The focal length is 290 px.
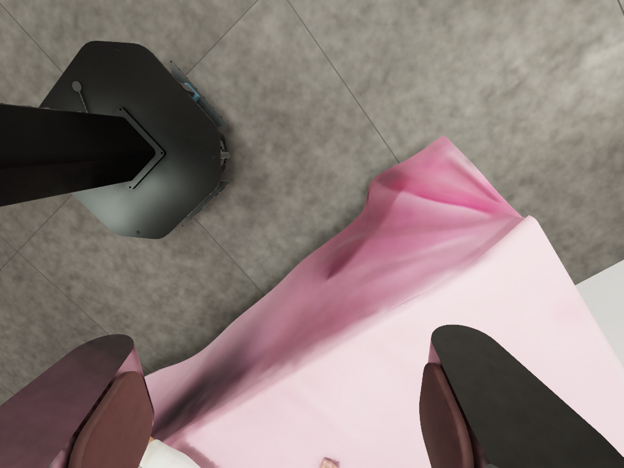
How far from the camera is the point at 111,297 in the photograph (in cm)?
137.8

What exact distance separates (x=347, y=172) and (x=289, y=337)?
0.712m

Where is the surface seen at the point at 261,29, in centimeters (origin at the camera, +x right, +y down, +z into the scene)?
(-17.6, -70.6, 98.9)

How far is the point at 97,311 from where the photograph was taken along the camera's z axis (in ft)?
4.624

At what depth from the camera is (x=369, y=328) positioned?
1.462 ft

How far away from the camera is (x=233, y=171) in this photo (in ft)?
3.766

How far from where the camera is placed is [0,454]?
6.4 centimetres

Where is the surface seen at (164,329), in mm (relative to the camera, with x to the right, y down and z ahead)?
(-727, 474, 1416)

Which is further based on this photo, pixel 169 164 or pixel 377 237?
pixel 169 164

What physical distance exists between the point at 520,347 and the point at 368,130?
85.0cm

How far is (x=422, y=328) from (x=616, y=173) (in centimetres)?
119.2

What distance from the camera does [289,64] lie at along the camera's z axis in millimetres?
1016

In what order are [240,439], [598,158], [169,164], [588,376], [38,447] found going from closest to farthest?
[38,447]
[588,376]
[240,439]
[169,164]
[598,158]

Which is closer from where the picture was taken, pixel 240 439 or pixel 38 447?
pixel 38 447

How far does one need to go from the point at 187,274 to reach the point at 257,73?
2.930 ft

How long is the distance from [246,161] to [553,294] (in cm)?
101.5

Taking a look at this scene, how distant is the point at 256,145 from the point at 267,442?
3.085ft

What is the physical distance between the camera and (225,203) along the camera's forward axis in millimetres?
1192

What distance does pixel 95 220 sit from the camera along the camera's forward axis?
4.130ft

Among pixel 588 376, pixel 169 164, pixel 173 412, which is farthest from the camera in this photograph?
pixel 169 164

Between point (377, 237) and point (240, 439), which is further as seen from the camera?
point (377, 237)

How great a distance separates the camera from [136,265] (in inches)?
51.72

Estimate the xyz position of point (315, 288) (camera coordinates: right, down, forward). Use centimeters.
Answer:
(0.9, 13.9, 73.2)
